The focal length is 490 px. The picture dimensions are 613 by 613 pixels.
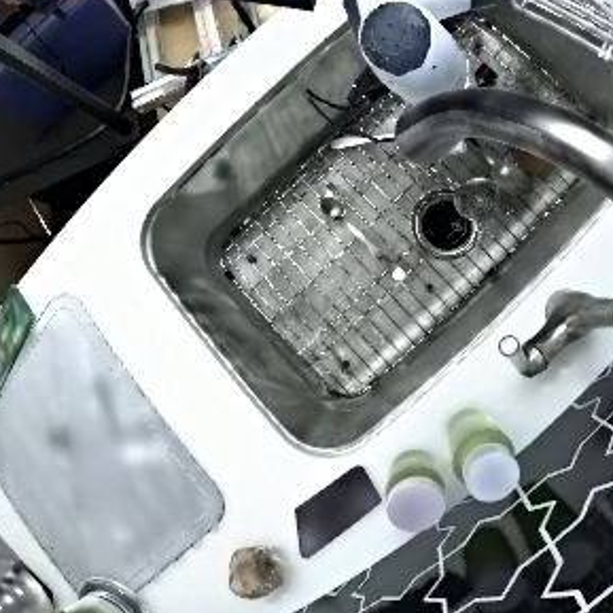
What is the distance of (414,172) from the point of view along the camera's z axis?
0.80 metres

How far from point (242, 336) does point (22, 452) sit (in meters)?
0.42

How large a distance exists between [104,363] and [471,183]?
624mm

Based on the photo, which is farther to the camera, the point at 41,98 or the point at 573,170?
the point at 41,98

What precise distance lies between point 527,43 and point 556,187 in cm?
26.5

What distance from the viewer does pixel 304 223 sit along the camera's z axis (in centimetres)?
83.1

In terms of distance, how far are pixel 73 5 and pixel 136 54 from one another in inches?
9.04

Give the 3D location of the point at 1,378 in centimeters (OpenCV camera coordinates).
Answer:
(-49.8, 13.3, 68.7)

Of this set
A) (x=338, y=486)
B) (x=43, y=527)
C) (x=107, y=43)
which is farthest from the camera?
(x=107, y=43)

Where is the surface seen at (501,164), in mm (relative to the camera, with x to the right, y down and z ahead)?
(325, -227, 732)

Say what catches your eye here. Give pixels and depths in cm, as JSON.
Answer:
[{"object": "faucet", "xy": [588, 317], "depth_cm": 41.8}, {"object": "drying mat", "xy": [90, 478], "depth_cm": 65.6}]

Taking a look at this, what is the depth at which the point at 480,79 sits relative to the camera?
1.891 ft

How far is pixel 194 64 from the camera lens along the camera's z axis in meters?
0.79

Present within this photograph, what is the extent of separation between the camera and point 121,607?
620 millimetres

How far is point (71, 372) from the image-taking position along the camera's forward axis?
0.66 meters

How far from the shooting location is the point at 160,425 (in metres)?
0.63

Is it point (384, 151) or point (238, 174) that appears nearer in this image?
point (238, 174)

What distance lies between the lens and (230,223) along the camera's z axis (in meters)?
0.83
